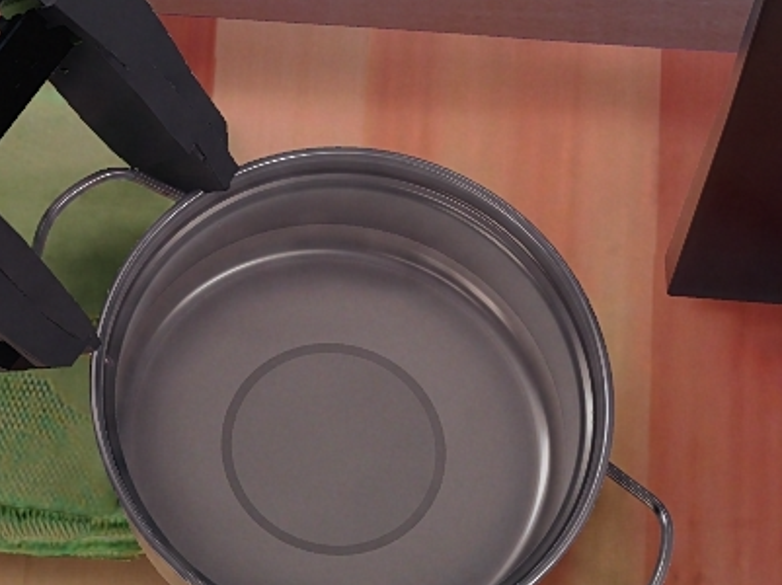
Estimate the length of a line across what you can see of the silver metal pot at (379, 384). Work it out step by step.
Physical size ≈ 9.8 cm
Opposite edges: (90, 384), (613, 384)
Size in the image = 613 - 90 = 523 px
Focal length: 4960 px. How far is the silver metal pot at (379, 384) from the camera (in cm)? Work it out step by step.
Depth = focal length × physical size / size in the image = 4960 × 9.8 / 523 = 92.9 cm
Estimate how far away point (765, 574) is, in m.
0.952
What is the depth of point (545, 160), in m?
0.998
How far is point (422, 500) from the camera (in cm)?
94.3
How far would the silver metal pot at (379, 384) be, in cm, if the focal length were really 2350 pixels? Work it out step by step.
Depth = focal length × physical size / size in the image = 2350 × 9.8 / 523 = 44.0 cm
